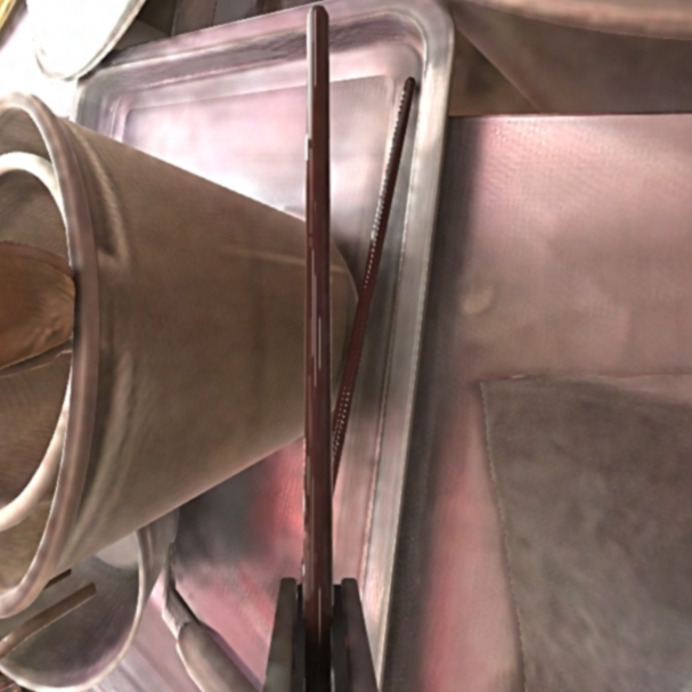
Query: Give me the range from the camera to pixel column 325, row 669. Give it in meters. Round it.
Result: approx. 0.14 metres
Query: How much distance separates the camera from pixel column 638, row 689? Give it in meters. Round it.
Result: approx. 0.21 metres
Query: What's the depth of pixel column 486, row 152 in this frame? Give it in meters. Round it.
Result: approx. 0.21 metres
